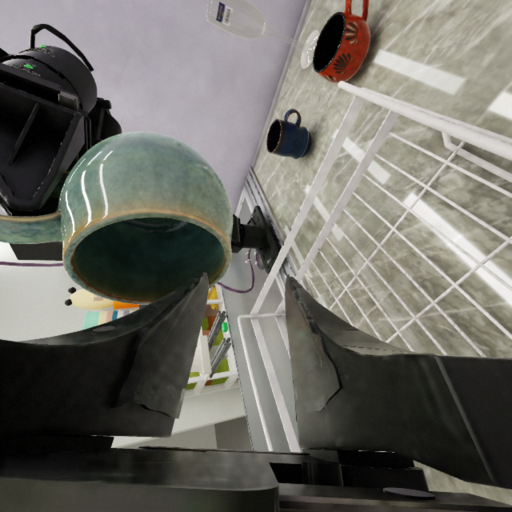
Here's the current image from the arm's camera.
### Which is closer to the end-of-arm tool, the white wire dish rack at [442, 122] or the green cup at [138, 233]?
Weighing the white wire dish rack against the green cup at [138, 233], the one closer to the hand is the green cup.

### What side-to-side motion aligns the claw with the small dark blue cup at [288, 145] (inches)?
The horizontal offset in the image from the tool tip to the small dark blue cup at [288, 145] is 2.2 inches right.

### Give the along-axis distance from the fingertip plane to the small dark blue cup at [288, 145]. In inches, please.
The along-axis distance from the fingertips to the small dark blue cup at [288, 145] works out to 15.2 inches.

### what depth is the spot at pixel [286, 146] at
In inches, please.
Measured from the camera, the spot at pixel [286, 146] is 18.6 inches away.

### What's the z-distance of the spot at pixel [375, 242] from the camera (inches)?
The spot at pixel [375, 242] sits 11.5 inches from the camera.

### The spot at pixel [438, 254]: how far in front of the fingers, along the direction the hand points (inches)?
The gripper's remaining advance to be level with the spot at pixel [438, 254] is 3.8 inches.

